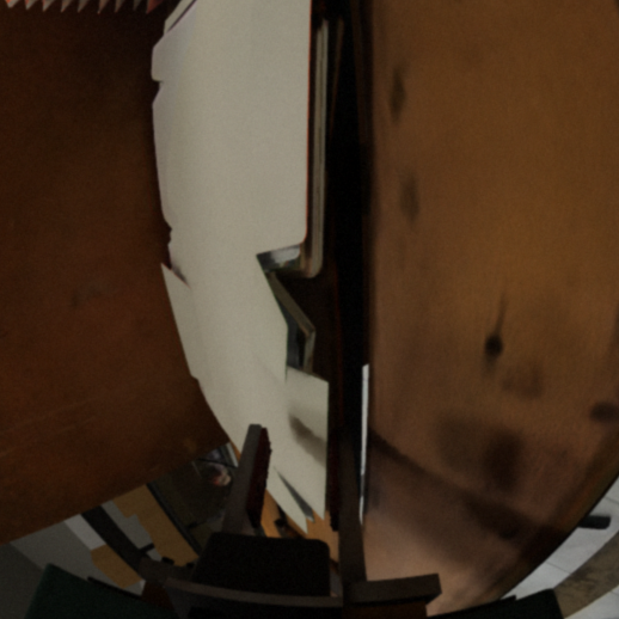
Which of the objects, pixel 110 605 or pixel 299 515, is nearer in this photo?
pixel 110 605

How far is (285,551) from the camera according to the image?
0.147ft

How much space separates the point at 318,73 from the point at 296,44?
0.059ft

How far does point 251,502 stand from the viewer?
0.093 meters

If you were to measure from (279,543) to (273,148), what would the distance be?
9.7 centimetres

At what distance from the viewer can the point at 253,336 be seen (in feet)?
0.438

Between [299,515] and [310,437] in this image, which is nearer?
[310,437]

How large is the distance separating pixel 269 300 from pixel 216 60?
0.331ft

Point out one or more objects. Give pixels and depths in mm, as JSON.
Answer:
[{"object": "flattened white carton", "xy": [164, 108], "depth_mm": 166}]

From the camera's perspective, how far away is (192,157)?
5.56 inches

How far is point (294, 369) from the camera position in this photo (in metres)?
0.120

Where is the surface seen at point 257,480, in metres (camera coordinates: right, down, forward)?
(-0.019, 0.061, 0.102)

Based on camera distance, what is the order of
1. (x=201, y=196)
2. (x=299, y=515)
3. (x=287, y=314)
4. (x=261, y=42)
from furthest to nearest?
(x=299, y=515), (x=201, y=196), (x=287, y=314), (x=261, y=42)

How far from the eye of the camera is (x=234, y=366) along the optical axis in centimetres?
17.4

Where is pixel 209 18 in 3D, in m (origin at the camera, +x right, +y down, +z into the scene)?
(-0.046, -0.128, 0.095)

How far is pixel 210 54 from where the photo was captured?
101mm

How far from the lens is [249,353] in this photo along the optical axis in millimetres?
146

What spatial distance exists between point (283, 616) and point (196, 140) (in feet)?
0.554
